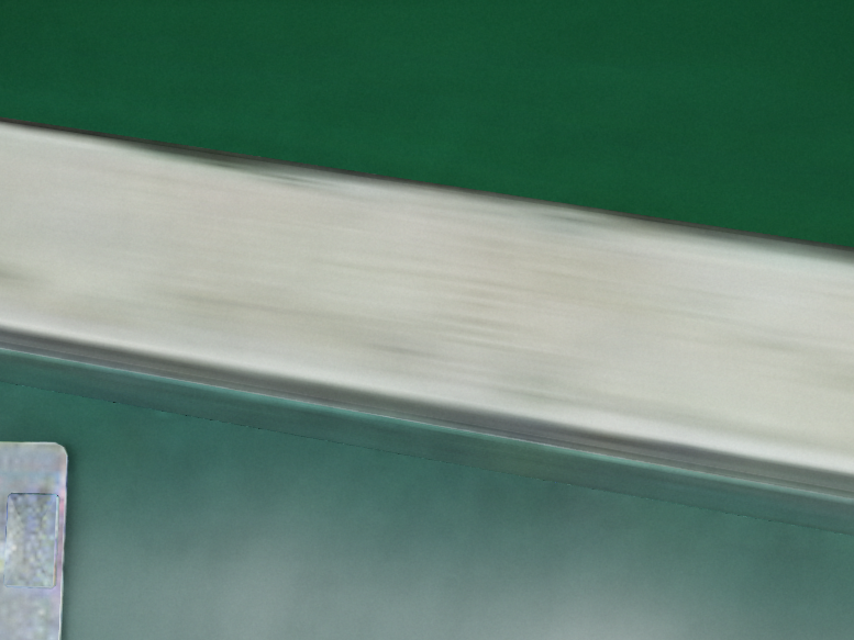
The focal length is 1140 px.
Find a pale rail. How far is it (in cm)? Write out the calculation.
Location: (628, 384)
Opposite edges: (315, 404), (352, 170)
Span in pixels = √((352 − 315)² + (404 − 170)²) = 237 px
Physical span ≈ 5.0 cm
Distance = focal length × physical span ÷ span in pixels = 1140 × 5.0 ÷ 237 = 24.1 cm
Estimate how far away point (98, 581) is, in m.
0.243
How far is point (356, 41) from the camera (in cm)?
25.1
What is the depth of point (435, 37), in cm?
24.9
